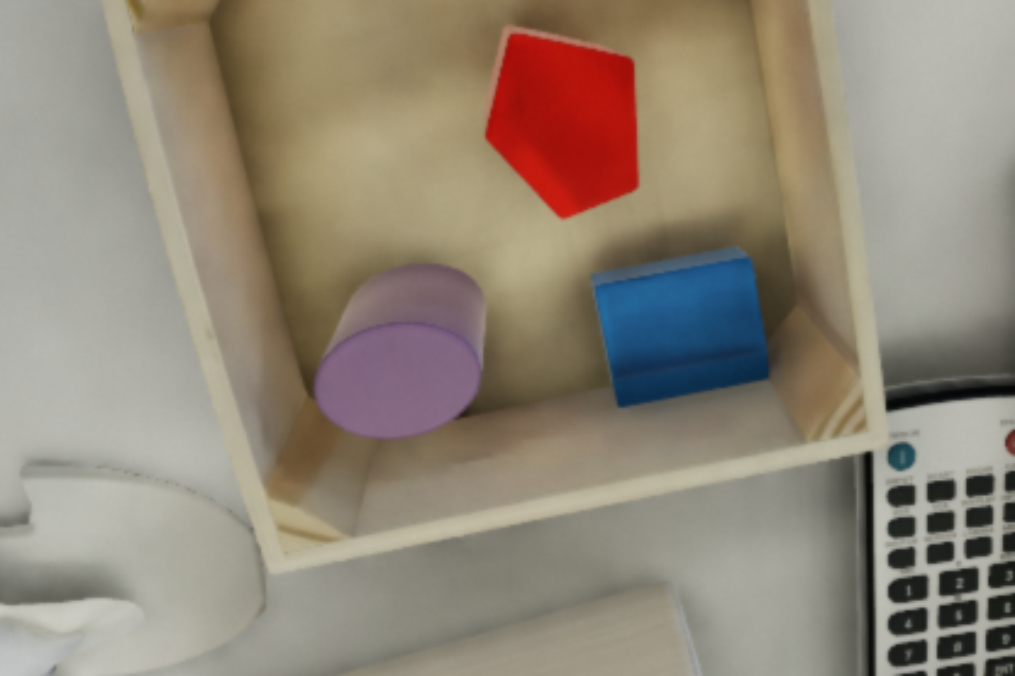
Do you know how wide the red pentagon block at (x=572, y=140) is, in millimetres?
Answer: roughly 28 mm
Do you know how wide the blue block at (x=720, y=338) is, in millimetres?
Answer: roughly 37 mm
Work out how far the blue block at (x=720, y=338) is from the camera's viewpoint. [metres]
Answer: roughly 0.283 m
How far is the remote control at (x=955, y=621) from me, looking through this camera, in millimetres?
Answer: roughly 323 mm
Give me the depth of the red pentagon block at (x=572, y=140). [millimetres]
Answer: roughly 226 mm
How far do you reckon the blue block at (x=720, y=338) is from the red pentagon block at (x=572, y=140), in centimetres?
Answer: roughly 7.0 cm
